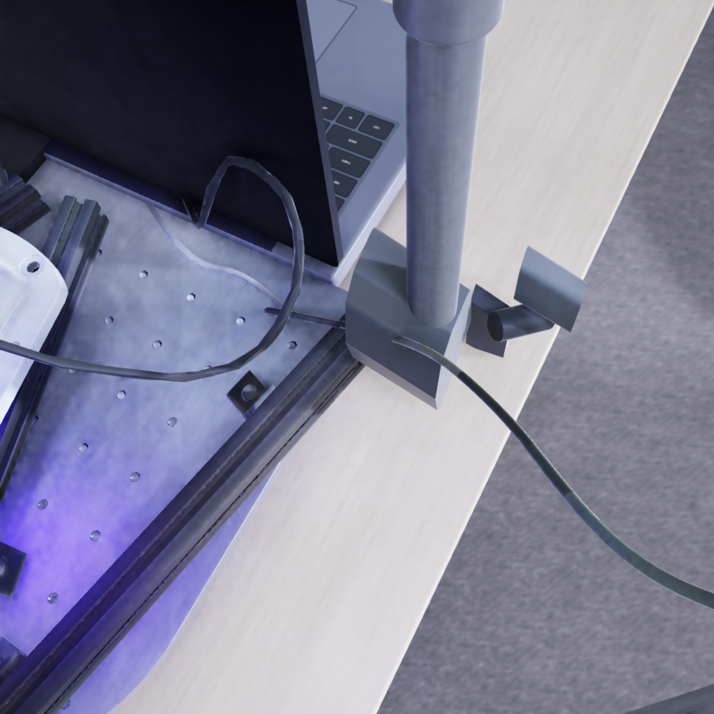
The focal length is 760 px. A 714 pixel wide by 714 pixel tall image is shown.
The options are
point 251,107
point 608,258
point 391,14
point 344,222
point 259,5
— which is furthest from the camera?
point 608,258

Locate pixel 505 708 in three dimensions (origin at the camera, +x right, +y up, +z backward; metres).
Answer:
(0.209, -0.492, -1.072)

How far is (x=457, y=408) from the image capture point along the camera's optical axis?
0.484 meters

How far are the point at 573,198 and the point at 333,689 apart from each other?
364 millimetres

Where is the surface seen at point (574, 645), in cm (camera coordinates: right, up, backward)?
(31.3, -41.6, -110.2)

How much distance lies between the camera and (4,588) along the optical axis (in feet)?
1.424

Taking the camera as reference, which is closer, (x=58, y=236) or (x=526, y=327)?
(x=526, y=327)

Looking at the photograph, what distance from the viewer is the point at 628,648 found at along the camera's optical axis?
109.5 centimetres

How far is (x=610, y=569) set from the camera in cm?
114.4

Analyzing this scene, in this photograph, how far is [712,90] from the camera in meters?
1.535

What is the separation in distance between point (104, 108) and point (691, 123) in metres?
1.337

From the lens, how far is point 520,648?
1.104 m

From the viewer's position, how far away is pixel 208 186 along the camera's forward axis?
0.464m

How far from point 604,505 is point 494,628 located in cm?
25.7

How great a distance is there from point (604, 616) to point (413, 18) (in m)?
1.070

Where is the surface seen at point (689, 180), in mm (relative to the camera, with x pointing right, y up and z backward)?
(627, 332, -1443)

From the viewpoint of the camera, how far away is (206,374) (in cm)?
40.0

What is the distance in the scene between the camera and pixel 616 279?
4.463ft

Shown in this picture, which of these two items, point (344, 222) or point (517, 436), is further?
point (344, 222)

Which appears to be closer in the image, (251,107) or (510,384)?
(251,107)

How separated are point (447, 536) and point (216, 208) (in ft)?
0.878

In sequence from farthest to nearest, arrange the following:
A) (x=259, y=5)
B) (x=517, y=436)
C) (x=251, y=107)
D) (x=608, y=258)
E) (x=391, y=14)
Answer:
(x=608, y=258) > (x=391, y=14) > (x=251, y=107) > (x=259, y=5) > (x=517, y=436)

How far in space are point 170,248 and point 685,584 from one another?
1.374 ft
